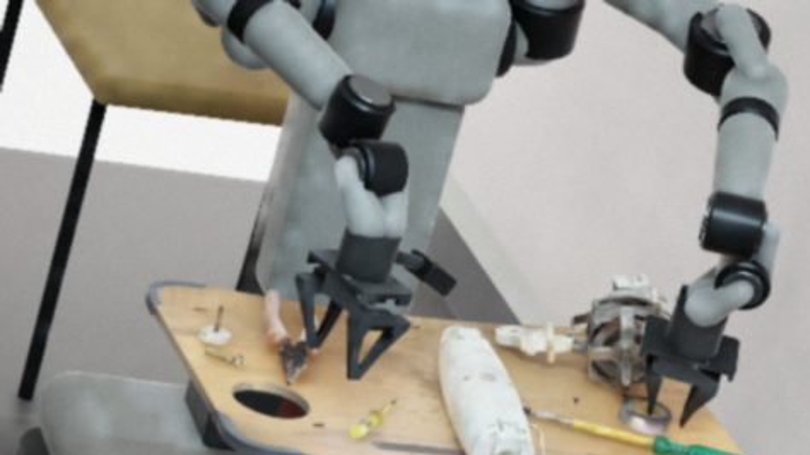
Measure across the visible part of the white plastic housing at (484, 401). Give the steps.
Real size ≈ 7.3 cm
Edges: (449, 415), (515, 391)
Size in pixels = √((515 - 449)² + (415 - 391)²) = 70 px
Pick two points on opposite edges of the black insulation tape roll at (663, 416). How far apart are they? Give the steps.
Real size ≈ 5.4 cm
Edges: (620, 407), (669, 423)
Size in pixels = √((669 - 620)² + (423 - 407)²) = 52 px
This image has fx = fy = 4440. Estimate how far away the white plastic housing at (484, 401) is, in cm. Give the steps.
Depth = focal length · real size / size in pixels = 4440 · 7.3 / 70 = 463.0 cm
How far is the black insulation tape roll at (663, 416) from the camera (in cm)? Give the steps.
Depth = focal length · real size / size in pixels = 4440 · 5.4 / 52 = 461.1 cm
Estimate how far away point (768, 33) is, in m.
4.714
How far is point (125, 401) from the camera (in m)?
5.174
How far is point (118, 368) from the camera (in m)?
5.726
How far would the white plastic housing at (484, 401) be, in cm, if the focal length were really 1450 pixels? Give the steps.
Depth = focal length · real size / size in pixels = 1450 · 7.3 / 70 = 151.2 cm
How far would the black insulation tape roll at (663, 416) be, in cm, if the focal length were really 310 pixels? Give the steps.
Depth = focal length · real size / size in pixels = 310 · 5.4 / 52 = 32.2 cm
